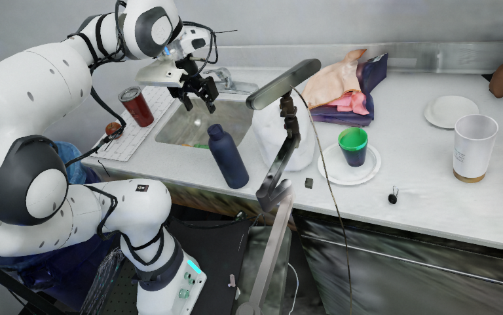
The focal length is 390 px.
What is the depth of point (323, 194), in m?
1.08
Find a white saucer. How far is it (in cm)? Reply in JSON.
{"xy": [450, 105], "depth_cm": 117.5}
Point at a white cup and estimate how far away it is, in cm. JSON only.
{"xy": [468, 146], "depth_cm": 89.0}
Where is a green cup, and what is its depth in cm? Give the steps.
Position in the image: (352, 136)
Endpoints: (337, 139), (367, 139)
Span in pixels = 367 − 337 = 30 px
Real span ≈ 8.0 cm
Distance from the camera = focal length × real span ÷ span in pixels = 390 × 8.0 ÷ 30 = 104.0 cm
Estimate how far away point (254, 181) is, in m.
1.19
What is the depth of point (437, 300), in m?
1.16
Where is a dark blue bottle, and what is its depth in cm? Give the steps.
Position in the image: (229, 157)
Endpoints: (218, 166), (240, 155)
Span in pixels = √((240 − 218)² + (166 − 155)²) = 25 px
Real span ≈ 7.2 cm
Distance from the camera = focal length × real span ÷ span in pixels = 390 × 7.2 ÷ 25 = 112.3 cm
